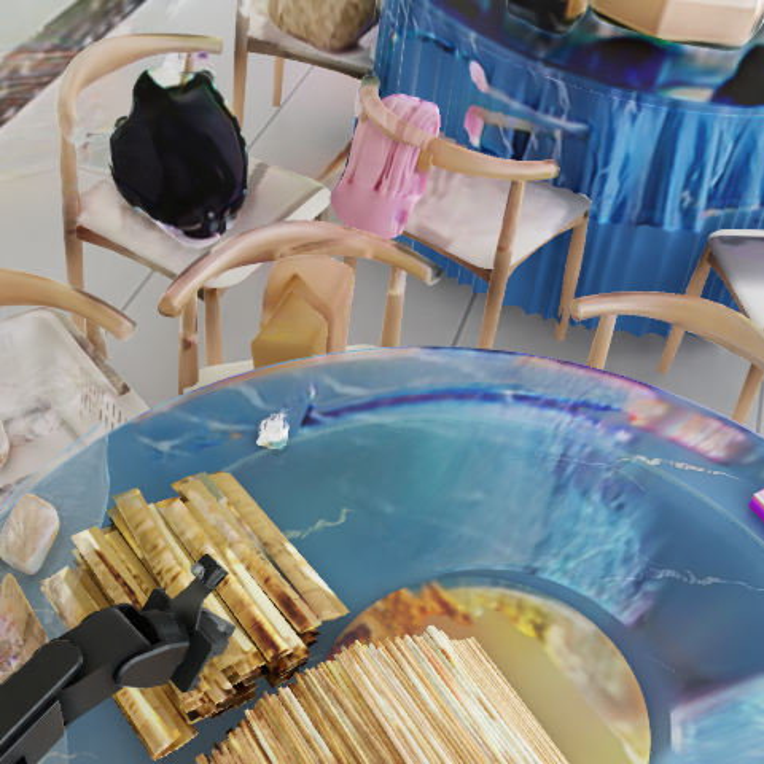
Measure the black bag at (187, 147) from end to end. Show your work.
Actual size ≈ 32.0 cm
Edges: (154, 221), (216, 85)
Size in the image = √((216 - 154)² + (221 - 85)²) = 149 px
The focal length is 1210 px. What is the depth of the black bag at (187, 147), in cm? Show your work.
Distance from the camera = focal length · actual size / size in the image = 1210 · 32.0 / 149 = 259.9 cm
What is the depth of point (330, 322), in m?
2.074
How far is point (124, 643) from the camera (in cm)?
118.9
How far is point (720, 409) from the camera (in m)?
3.072
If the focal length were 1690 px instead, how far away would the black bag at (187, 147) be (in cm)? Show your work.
Distance from the camera = focal length · actual size / size in the image = 1690 · 32.0 / 149 = 363.0 cm
